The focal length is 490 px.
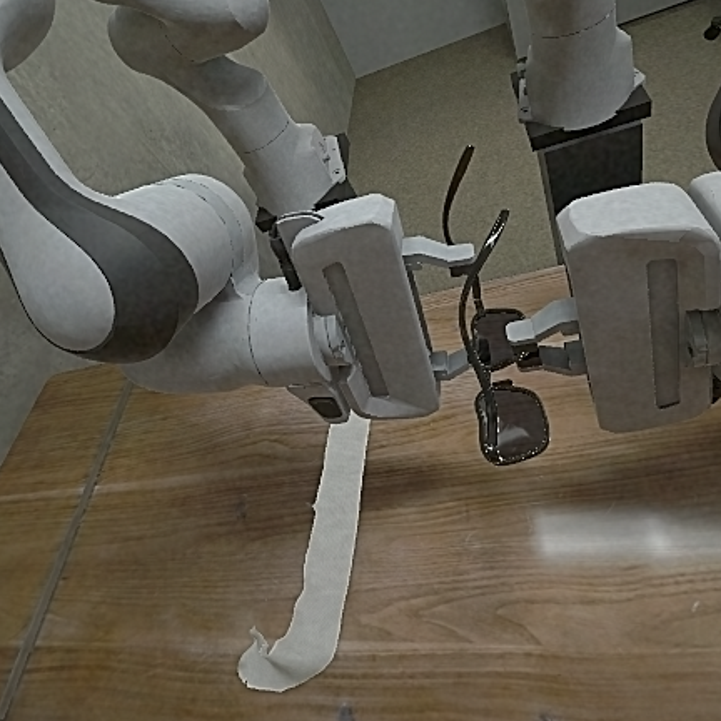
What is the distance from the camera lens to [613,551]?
45.3cm

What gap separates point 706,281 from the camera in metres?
0.26

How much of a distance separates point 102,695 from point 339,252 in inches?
21.91

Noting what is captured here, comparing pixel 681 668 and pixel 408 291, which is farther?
pixel 681 668

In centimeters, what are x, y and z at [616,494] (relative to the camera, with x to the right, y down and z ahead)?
(23.4, 11.1, 47.0)

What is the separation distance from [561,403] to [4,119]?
0.52 metres

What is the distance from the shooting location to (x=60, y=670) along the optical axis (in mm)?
627

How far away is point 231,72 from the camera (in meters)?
0.69

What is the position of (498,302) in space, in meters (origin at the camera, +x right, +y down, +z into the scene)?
(0.176, -0.085, 0.615)

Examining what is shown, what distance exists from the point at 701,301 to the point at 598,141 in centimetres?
54.7

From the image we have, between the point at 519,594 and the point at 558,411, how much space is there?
174 millimetres

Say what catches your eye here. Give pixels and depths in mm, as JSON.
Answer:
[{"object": "white bandage", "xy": [299, 658], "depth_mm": 500}]

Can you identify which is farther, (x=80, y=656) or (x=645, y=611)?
(x=80, y=656)

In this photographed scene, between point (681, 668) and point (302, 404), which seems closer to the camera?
point (681, 668)

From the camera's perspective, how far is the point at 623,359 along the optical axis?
32.4 cm

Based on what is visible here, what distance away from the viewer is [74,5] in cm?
102.5

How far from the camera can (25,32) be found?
0.29 metres

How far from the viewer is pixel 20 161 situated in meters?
0.25
